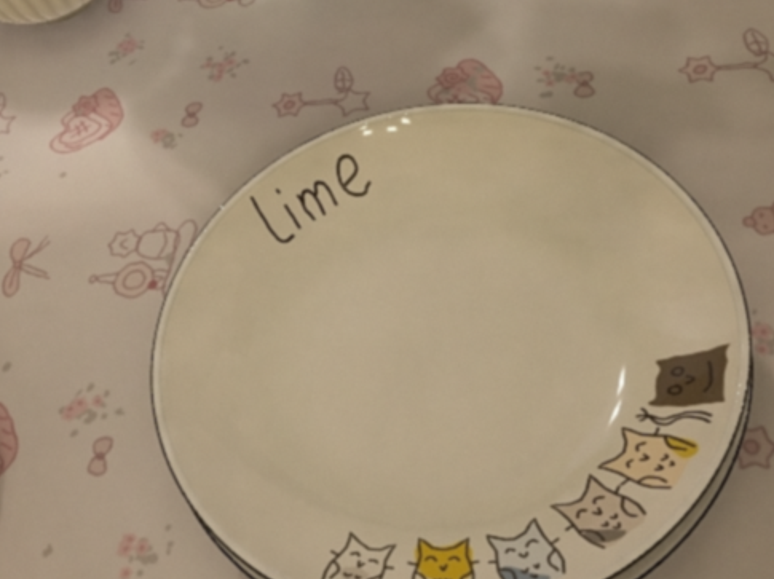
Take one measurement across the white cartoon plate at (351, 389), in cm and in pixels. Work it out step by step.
Real size ≈ 20.2 cm
Edge pixels: (152, 364), (751, 364)
Size in pixels = 751 - 152 = 599 px
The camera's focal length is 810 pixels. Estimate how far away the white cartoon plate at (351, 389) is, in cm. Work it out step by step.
Depth = focal length × real size / size in pixels = 810 × 20.2 / 599 = 27.3 cm
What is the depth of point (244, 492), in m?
0.27
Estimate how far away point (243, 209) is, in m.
0.32
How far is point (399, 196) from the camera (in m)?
0.33
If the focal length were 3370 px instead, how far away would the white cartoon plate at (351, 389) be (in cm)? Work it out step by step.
Depth = focal length × real size / size in pixels = 3370 × 20.2 / 599 = 113.6 cm
